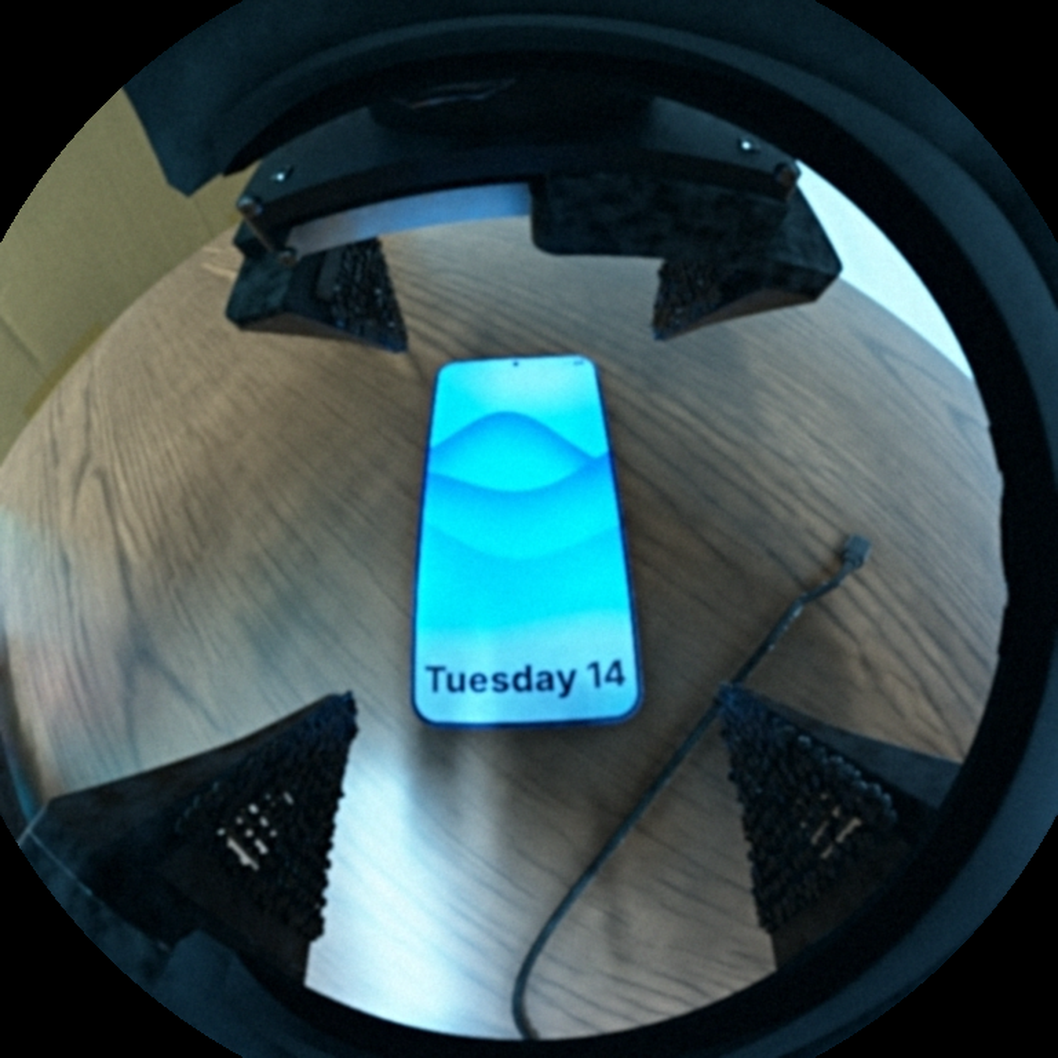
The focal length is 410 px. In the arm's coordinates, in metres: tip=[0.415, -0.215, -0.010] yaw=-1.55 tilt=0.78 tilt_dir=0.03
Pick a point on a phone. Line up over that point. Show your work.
Phone: pixel (529, 656)
Going straight down, the gripper lands at: (537, 718)
Offset right in the picture ~ -0.003 m
Offset up in the picture ~ 0.020 m
Picture right, in the arm's axes = (cos(yaw), sin(yaw)) = (cos(-1.55), sin(-1.55)) = (0.021, -1.000)
Picture up, in the arm's axes = (-sin(yaw), cos(yaw)) = (1.000, 0.021)
Move = offset right * picture right + offset up * picture up = -0.003 * (0.021, -1.000) + 0.020 * (1.000, 0.021) = (0.020, 0.003) m
Target = tip + move = (0.415, -0.215) + (0.020, 0.003) = (0.435, -0.212) m
Length of the move = sqrt(0.020**2 + 0.003**2) = 0.02022 m
Lined up before moving (within 0.02 m)? 0.02022 >= 0.02, so no
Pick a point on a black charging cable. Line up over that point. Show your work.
Black charging cable: pixel (699, 729)
Going straight down, the gripper lands at: (537, 718)
Offset right in the picture ~ 0.049 m
Offset up in the picture ~ -0.007 m
Picture right, in the arm's axes = (cos(yaw), sin(yaw)) = (cos(-1.55), sin(-1.55)) = (0.021, -1.000)
Picture up, in the arm's axes = (-sin(yaw), cos(yaw)) = (1.000, 0.021)
Move = offset right * picture right + offset up * picture up = 0.049 * (0.021, -1.000) + (-0.007) * (1.000, 0.021) = (-0.006, -0.049) m
Target = tip + move = (0.415, -0.215) + (-0.006, -0.049) = (0.409, -0.264) m
Length of the move = sqrt((-0.006)**2 + (-0.049)**2) = 0.049 m
Lined up before moving (within 0.02 m)? 0.049 >= 0.02, so no
